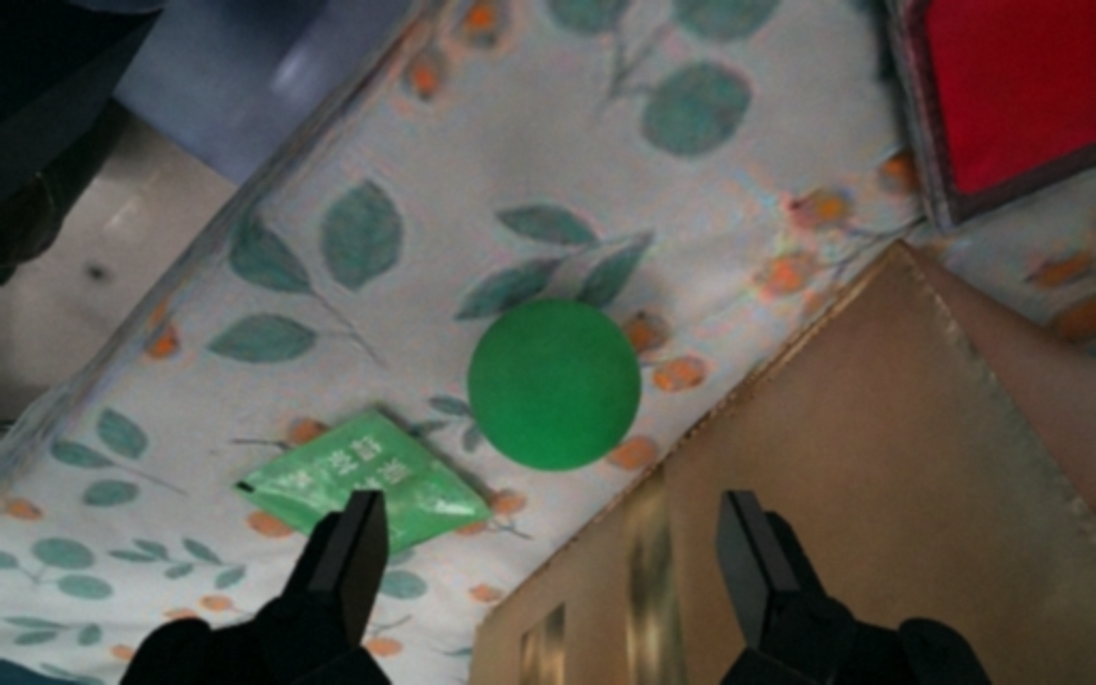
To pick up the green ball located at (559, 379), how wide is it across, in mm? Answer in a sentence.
The width across the green ball located at (559, 379) works out to 60 mm.
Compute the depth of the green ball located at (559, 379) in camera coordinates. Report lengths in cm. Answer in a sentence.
The green ball located at (559, 379) sits 21.3 cm from the camera.
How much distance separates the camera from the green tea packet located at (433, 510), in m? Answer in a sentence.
From the viewpoint of this photo, the green tea packet located at (433, 510) is 0.335 m away.
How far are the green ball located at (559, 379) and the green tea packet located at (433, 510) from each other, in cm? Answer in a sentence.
The direct distance between the green ball located at (559, 379) and the green tea packet located at (433, 510) works out to 15.4 cm.
